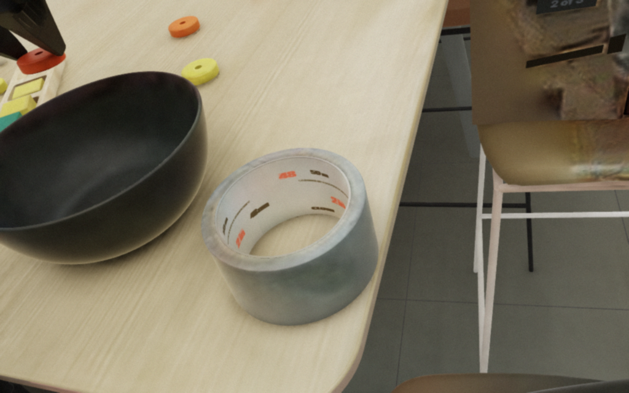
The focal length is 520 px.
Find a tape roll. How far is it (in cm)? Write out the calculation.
Position in the image: (253, 198)
Edges: (257, 157), (335, 313)
Apparent size = √((335 - 257)² + (313 - 157)²) = 174 px
Actual size ≈ 10.4 cm
Distance = focal length × actual size / apparent size = 520 × 10.4 / 174 = 31.1 cm
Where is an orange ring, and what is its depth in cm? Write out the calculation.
Position in the image: (182, 26)
Edges: (169, 32), (198, 21)
Apparent size = √((198 - 169)² + (32 - 21)²) = 31 px
Actual size ≈ 3.7 cm
Distance = focal length × actual size / apparent size = 520 × 3.7 / 31 = 62.1 cm
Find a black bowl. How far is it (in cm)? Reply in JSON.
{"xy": [57, 201], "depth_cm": 41.1}
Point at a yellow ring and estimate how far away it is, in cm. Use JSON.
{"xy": [197, 68], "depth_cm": 53.0}
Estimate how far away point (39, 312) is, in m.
0.34
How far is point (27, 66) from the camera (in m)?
0.41
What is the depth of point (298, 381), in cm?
26.1
